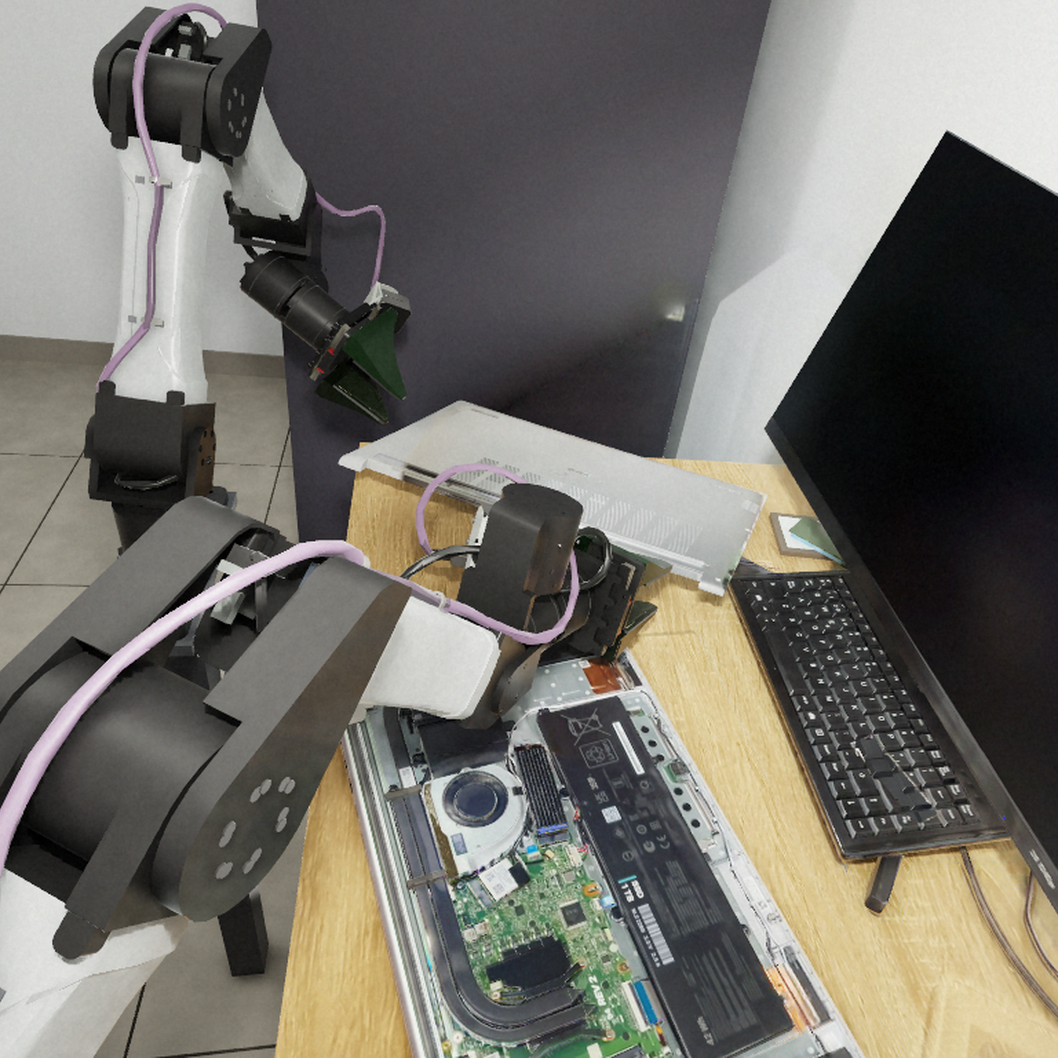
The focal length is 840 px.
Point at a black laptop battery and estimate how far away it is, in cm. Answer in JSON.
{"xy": [711, 973], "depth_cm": 52.8}
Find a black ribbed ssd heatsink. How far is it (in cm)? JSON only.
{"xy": [547, 817], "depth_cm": 59.3}
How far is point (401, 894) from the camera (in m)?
0.54
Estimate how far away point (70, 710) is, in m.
0.26
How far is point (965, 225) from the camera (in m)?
0.69
